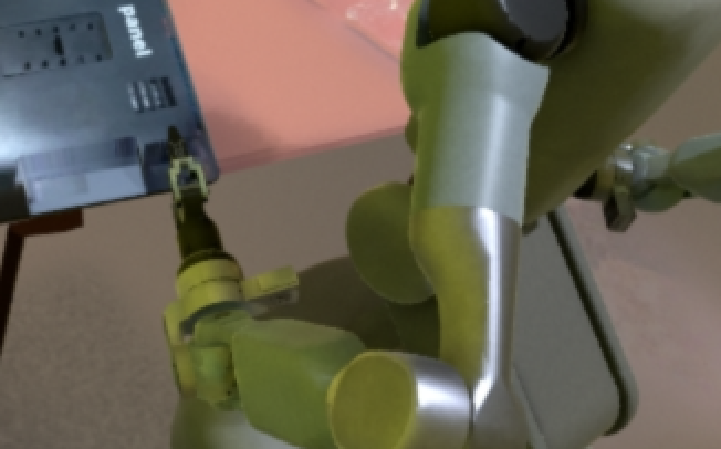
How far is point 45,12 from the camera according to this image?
1336 millimetres

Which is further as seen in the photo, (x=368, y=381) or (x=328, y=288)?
(x=328, y=288)

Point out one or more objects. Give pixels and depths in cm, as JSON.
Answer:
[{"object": "black monitor", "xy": [74, 105], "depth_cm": 125.0}]

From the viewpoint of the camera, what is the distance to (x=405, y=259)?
1220 millimetres

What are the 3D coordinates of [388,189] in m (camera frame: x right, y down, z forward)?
(0.030, -0.040, 1.227)

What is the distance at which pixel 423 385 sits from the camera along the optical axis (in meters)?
0.756

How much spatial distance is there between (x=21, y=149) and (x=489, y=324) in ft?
2.133

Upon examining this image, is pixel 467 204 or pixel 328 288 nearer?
pixel 467 204

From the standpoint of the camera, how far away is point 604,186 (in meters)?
1.551

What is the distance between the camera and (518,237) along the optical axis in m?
0.842

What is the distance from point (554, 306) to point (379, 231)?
0.782 feet

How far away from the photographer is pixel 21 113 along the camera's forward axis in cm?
123.3

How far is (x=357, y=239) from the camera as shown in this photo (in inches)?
49.90

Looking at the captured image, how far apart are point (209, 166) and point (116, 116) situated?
12.8cm

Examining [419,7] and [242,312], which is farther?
[242,312]

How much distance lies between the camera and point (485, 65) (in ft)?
2.820

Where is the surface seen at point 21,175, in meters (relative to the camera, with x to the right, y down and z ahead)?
(-0.384, -0.055, 1.182)

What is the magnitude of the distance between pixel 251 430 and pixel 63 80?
1.691ft
